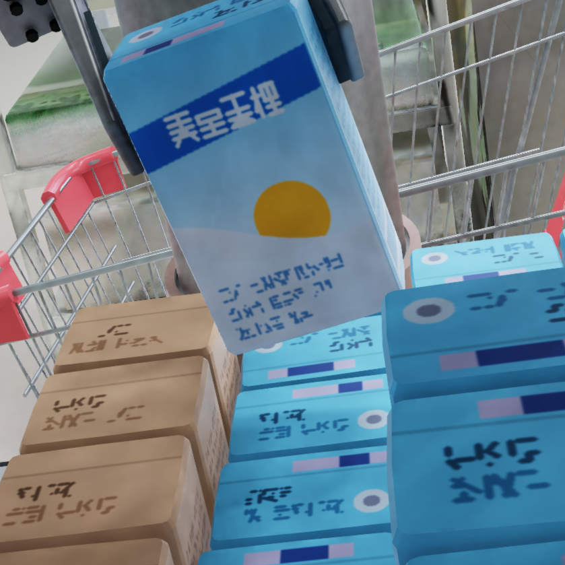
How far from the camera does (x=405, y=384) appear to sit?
196mm

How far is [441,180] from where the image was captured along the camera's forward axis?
95.4cm

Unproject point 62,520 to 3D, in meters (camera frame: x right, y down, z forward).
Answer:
(-0.054, 0.058, 0.290)

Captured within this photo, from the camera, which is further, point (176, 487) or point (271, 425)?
point (271, 425)

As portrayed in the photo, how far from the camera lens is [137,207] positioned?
1544 mm

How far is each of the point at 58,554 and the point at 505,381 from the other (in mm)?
132

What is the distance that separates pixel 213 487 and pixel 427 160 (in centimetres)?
120.7

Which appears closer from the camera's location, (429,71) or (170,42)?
(170,42)

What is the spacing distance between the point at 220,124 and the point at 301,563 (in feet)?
0.359

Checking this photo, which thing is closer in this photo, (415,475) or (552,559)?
(552,559)

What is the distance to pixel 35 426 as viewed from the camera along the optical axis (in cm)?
33.1

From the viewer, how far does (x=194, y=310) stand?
37.6 cm

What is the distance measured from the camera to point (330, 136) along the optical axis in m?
0.292

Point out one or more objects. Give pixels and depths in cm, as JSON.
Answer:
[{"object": "small blue drink carton", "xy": [279, 159], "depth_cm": 29.5}]

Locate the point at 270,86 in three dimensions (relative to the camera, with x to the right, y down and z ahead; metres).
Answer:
(-0.003, -0.048, 0.286)

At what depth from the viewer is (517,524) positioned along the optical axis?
16.1cm

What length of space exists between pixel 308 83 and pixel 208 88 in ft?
0.080

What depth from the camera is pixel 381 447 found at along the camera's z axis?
329 mm
